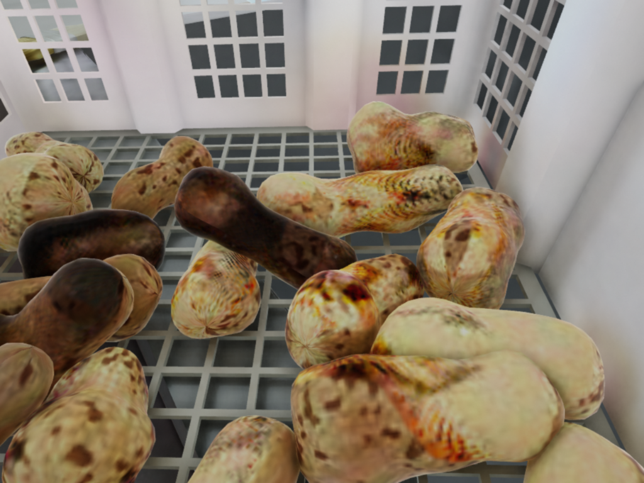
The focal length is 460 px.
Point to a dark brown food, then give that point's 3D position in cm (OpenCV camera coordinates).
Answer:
[228,198], at (-3.3, -1.5, 16.2)

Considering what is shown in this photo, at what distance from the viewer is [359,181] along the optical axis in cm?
19.6

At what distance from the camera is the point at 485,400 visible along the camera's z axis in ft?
0.363

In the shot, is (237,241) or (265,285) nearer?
(237,241)

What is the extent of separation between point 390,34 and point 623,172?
0.568 feet

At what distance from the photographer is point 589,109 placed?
154 millimetres

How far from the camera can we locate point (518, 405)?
11.1cm

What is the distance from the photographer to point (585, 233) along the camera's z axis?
0.540ft

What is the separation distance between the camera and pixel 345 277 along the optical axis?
14.5cm

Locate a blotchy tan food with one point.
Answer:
(445, 263)

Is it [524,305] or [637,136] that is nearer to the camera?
[637,136]

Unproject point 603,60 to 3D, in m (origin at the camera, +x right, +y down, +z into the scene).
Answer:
(0.088, -0.057, 0.145)

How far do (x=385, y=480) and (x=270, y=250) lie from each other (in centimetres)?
8.4

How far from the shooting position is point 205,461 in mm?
115

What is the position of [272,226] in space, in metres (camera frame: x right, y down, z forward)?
(-0.018, -0.005, 0.167)

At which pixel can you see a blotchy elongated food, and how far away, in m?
(392, 410), 0.109 m

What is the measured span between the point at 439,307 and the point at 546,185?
77mm

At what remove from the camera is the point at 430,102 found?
0.297 m

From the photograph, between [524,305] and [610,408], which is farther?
[524,305]
